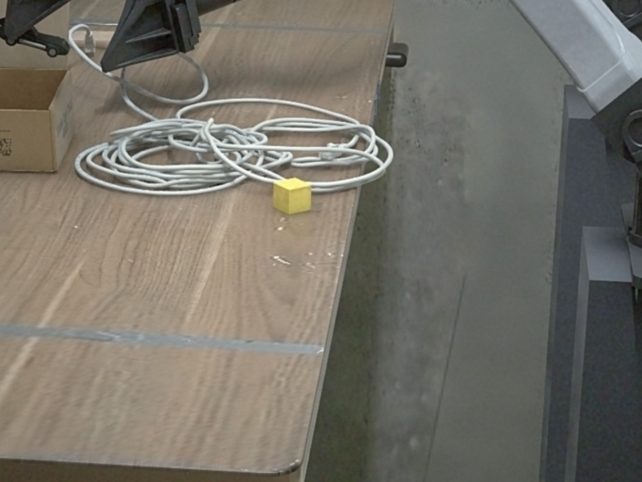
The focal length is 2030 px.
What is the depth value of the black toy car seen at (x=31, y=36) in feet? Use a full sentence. The camera sees the black toy car seen at (x=31, y=36) at a depth of 6.1 ft.
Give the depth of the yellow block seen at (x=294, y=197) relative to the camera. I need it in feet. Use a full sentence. From where the picture was taken, the yellow block seen at (x=294, y=197) is about 5.9 ft away.
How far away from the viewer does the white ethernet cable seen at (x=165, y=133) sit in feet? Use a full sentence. From where the picture was taken, the white ethernet cable seen at (x=165, y=133) is about 6.5 ft away.
